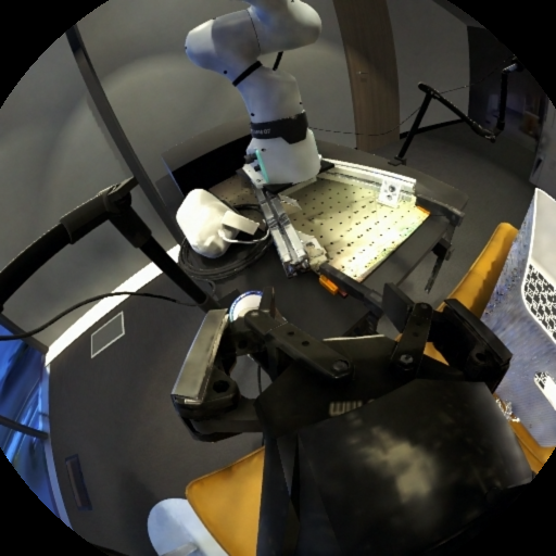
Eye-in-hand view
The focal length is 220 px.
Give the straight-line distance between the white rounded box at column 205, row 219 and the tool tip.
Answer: 25.7cm
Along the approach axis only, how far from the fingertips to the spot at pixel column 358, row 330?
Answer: 12.6cm
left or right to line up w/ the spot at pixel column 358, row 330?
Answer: Right
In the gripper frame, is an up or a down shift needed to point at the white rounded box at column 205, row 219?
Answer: Up
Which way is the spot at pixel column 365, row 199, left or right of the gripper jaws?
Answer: Right
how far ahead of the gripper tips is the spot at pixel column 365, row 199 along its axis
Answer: 31.4cm
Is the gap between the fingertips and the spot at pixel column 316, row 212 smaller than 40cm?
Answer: Yep
